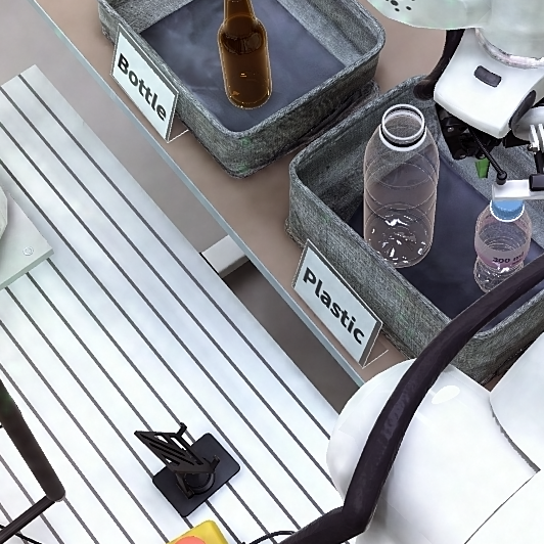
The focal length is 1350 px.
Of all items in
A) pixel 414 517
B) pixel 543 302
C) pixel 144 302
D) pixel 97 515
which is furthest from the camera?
pixel 144 302

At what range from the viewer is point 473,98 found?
100.9 centimetres

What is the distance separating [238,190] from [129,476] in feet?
1.11

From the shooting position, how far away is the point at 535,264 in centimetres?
80.6

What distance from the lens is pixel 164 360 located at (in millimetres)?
1561

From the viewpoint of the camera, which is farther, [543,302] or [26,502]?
[26,502]

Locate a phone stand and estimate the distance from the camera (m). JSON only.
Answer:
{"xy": [201, 458], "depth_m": 1.439}

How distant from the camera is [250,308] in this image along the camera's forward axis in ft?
7.83

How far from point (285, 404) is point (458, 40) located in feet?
1.68

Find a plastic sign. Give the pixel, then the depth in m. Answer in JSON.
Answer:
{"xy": [336, 314], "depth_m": 1.381}

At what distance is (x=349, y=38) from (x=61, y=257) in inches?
16.97

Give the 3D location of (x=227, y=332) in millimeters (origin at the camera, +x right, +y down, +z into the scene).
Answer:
(-52, 71, 1572)

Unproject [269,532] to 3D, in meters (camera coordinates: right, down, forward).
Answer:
(-0.003, 0.281, 1.458)

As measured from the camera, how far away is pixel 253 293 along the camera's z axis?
2399 mm

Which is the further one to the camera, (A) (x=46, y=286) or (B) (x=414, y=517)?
(A) (x=46, y=286)

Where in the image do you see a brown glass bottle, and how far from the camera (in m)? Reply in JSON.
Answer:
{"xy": [234, 42], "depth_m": 1.434}

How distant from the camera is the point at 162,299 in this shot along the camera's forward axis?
5.240 ft

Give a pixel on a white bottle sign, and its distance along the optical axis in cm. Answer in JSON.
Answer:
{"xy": [135, 73], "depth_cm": 152.4}

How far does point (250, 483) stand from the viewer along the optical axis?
4.871 feet

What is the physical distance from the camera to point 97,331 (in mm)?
1582

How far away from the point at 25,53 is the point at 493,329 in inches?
64.74

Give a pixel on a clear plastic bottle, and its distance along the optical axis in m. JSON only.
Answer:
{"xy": [413, 186], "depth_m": 1.278}
